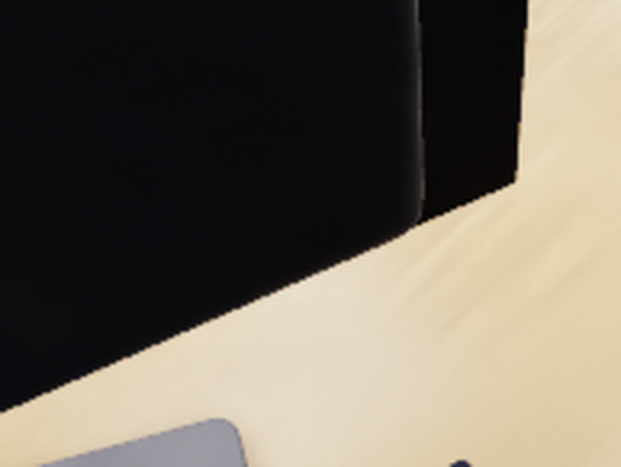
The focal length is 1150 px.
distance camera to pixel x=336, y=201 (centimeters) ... 34.1
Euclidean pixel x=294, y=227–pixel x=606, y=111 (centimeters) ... 34.6
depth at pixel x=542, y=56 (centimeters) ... 67.5
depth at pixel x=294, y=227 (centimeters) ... 34.0
